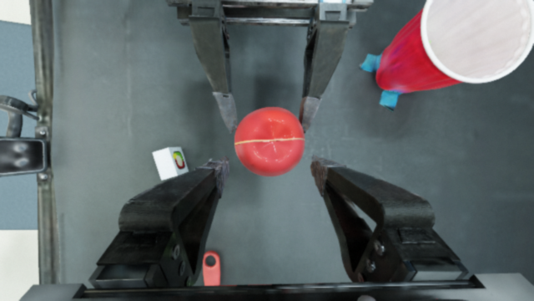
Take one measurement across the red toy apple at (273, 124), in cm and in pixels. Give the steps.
True size ≈ 4.6 cm
Edge pixels: (237, 127), (299, 122)
Size in pixels = √((299 - 237)² + (127 - 122)²) = 62 px
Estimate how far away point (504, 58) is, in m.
0.18
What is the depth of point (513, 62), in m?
0.17
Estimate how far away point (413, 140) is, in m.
0.28
